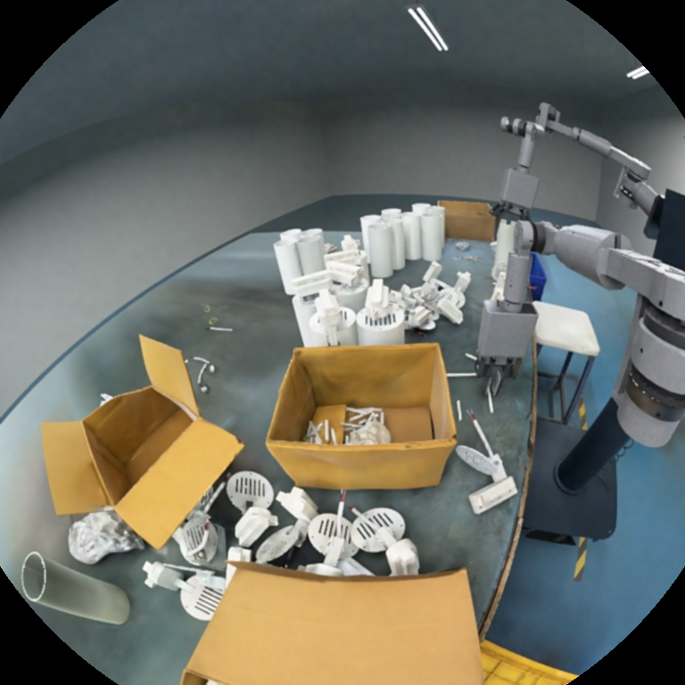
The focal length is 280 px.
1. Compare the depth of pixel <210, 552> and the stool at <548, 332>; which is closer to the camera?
Pixel <210, 552> is in front.
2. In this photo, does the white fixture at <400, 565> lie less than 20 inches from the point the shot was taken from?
Yes
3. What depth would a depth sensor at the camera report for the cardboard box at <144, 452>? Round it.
20 inches from the camera.
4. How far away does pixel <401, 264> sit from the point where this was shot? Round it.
Estimated at 42 inches.
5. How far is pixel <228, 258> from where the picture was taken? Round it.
62 inches or so.
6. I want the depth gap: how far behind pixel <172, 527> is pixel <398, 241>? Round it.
Roughly 30 inches.
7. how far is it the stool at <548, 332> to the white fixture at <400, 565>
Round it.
Straight line: 45 inches.
